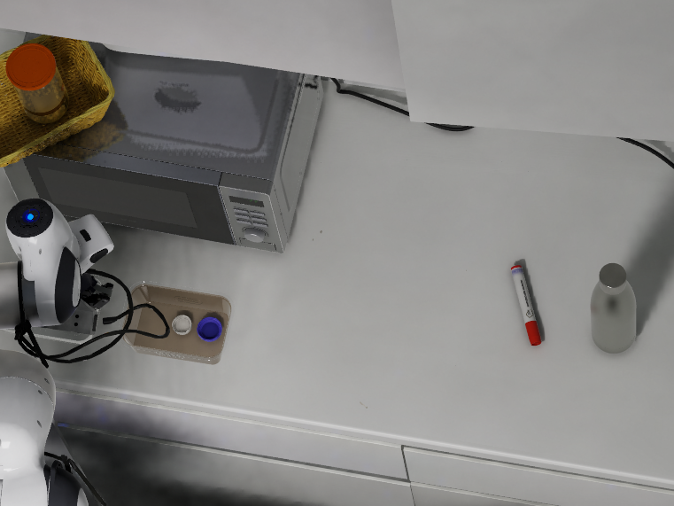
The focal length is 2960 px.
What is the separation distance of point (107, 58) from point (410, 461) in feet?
2.596

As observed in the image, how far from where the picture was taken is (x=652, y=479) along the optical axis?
14.789 ft

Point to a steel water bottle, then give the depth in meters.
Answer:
(619, 323), 4.458 meters

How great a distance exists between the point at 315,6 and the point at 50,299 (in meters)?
0.653

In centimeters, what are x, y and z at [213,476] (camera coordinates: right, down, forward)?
(-20.9, 37.6, 498.1)

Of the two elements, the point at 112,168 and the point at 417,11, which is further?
the point at 112,168

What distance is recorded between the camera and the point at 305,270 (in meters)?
4.684

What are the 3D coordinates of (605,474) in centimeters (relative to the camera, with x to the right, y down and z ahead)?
(41.1, 33.9, 452.7)

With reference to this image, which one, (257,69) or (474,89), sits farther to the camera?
(257,69)

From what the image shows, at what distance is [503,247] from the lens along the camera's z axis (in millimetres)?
4669

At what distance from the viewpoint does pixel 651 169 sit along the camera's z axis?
469.7 cm

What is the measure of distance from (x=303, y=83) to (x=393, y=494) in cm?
73.5

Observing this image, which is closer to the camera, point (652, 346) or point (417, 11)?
point (417, 11)

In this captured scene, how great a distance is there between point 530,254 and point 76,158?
0.733m

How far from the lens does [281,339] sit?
464.4 cm

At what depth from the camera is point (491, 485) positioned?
470.5 cm

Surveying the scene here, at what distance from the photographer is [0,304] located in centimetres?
425.9

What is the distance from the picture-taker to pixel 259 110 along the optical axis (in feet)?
14.805
